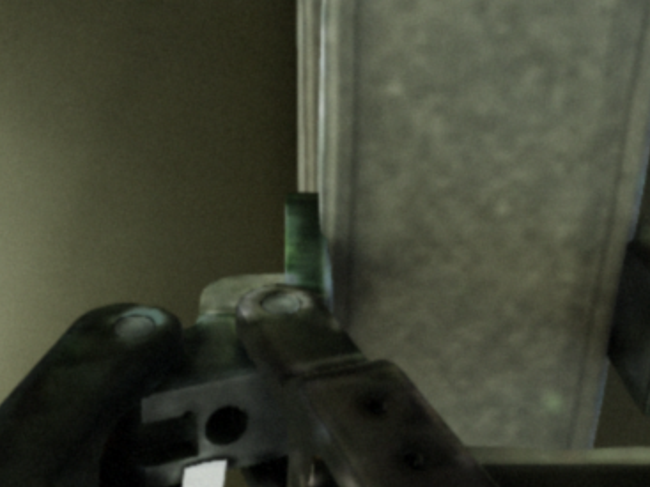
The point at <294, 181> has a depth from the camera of 235 millimeters.
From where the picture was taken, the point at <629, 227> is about 148 millimeters away.
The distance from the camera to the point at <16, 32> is 213 millimeters.
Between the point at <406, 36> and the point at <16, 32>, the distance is 117 millimeters.
